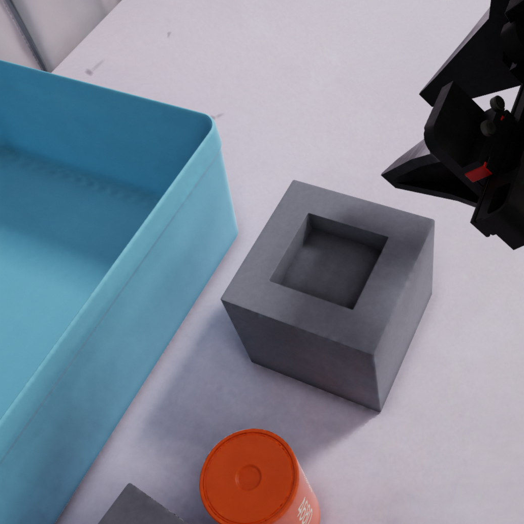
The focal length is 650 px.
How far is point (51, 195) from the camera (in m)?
0.51
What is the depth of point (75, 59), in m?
0.61
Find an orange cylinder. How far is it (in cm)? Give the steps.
Location: (267, 512)
Opposite edges: (214, 520), (304, 474)
Span in the image = √((304 − 214)² + (520 − 474)²) = 101 px
Real span ≈ 4.6 cm
Depth = focal length × real span ÷ span in the image = 650 × 4.6 ÷ 101 = 29.6 cm
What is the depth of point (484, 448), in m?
0.37
